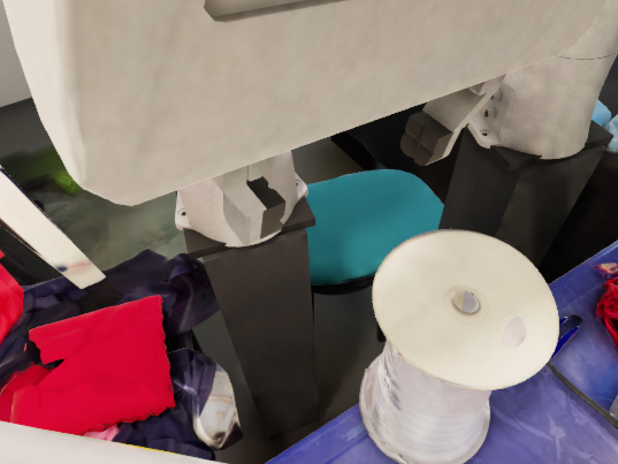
Camera-to-white spool at x=497, y=335 range? Approximately 278 millimeters
Camera-to-spot at pixel x=160, y=103 range? Approximately 83 millimeters
Camera-to-spot at pixel x=170, y=421 range? Approximately 653 millimeters
Camera-to-red fabric at x=131, y=371 range? Approximately 669 millimeters
